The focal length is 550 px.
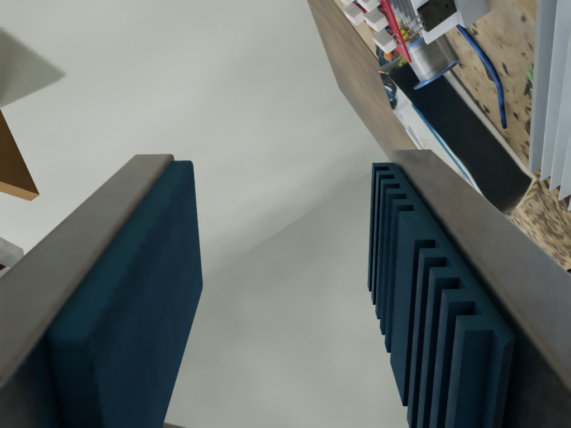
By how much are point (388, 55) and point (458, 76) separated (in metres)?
0.115

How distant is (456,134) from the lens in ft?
1.895

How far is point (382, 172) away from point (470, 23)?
40.0 cm

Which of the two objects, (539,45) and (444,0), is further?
(444,0)

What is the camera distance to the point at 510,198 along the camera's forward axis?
56.4 cm

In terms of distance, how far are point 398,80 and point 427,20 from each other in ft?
0.629

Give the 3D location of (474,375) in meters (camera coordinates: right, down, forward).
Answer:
(0.014, 0.012, 0.040)

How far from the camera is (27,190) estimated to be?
0.913m

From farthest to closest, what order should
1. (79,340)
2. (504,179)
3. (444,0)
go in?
(504,179), (444,0), (79,340)

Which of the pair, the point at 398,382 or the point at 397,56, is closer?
the point at 398,382

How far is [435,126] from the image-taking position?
58.4cm

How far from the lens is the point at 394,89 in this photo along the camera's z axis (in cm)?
68.5

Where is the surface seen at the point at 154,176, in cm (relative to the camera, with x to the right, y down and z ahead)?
(-1.7, -0.5, 7.1)

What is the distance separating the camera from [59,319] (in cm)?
4.0

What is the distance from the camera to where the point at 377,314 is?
0.078 meters

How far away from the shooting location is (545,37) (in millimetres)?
271

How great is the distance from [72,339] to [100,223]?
1.9 centimetres

